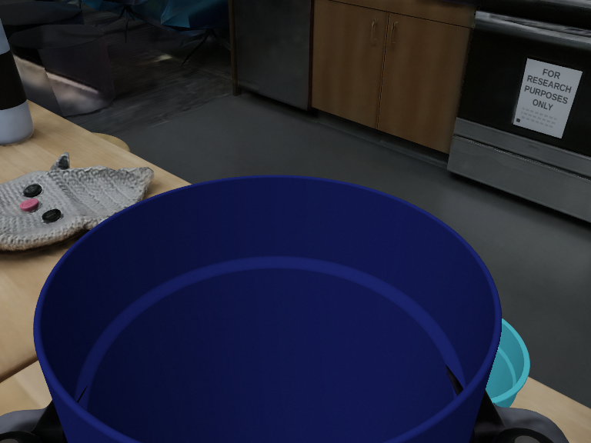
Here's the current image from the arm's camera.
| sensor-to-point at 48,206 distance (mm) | 576 |
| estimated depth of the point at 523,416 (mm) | 113 |
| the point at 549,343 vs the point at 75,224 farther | point at 549,343 |
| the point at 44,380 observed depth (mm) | 404 |
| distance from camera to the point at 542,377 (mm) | 1696 |
